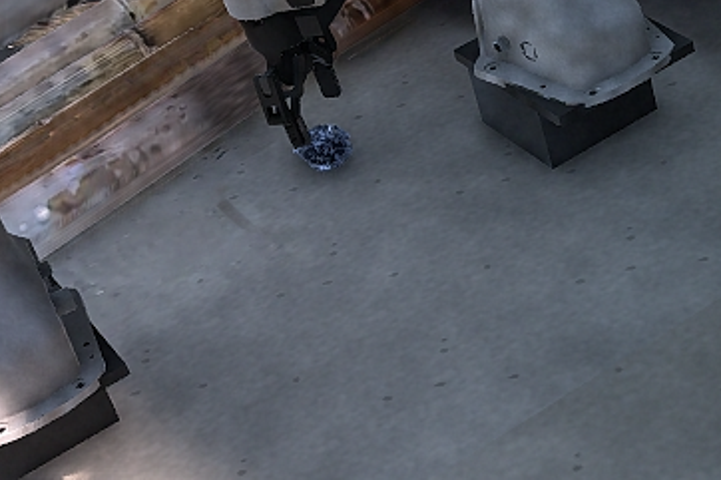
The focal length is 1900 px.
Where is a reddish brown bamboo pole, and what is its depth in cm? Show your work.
Position in the image: (236, 98)
Endpoints: (121, 123), (158, 179)
Apparent span = sqrt((158 - 121)^2 + (179 - 123)^2) = 67 px
Physical span ≈ 7.5 cm
Distance = focal length * physical span / apparent span = 1900 * 7.5 / 67 = 212.7 cm
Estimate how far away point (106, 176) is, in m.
2.117
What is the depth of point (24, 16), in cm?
253.3
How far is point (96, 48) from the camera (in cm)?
236.4
